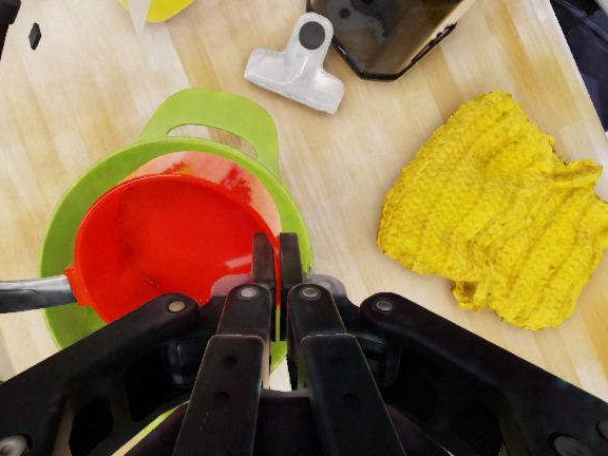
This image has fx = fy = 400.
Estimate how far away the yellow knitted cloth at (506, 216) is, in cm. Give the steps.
Actual span: about 19.5 cm
Edge pixels: (418, 152), (590, 278)
Span in pixels = sqrt((590 - 418)^2 + (278 - 152)^2) = 213 px
Distance = focal length * actual span / span in pixels = 400 * 19.5 / 213 = 36.6 cm
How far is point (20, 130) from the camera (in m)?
0.357
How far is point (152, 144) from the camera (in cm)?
28.0
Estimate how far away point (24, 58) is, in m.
0.360
